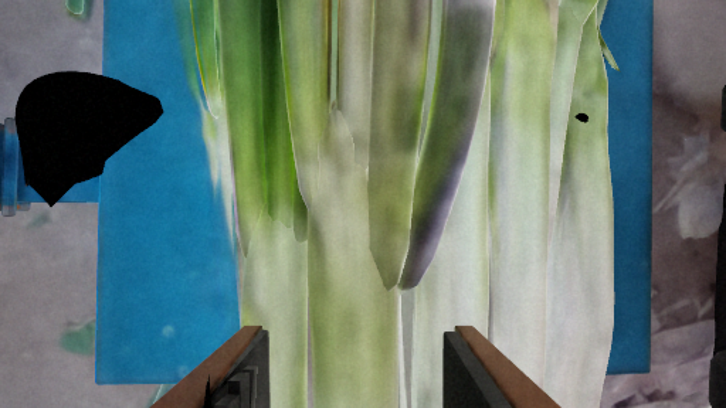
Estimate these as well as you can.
Prompt: What direction, left or right, puts the gripper in line with the green onion at (202, 10)? Tell me briefly.
Response: My answer: left.

Prompt: Do you need to move left to be aligned with the spot at (543, 319)?
Response: No.

Prompt: The distance from the gripper fingertips to the spot at (716, 405) is what? Measure in m. Tell me briefly.
Response: Around 0.388 m, I'd say.

Prompt: tell me up or down in the wrist image to point at the green onion at (202, 10)
Tell me briefly.
Response: Direction: up.

Prompt: The spot at (428, 207) sits on which side of the fingers, left or right? Tell me briefly.
Response: My answer: right.

Prompt: Tell me whether the hand should shift up or down, as the wrist camera sees it, to point at the spot at (428, 207). Tell me briefly.
Response: Direction: up.

Prompt: What is the remaining forward travel for the fingers to reach the green onion at (202, 10)? Measure in m. Tell me briefly.
Response: Roughly 0.108 m ahead of the tips.

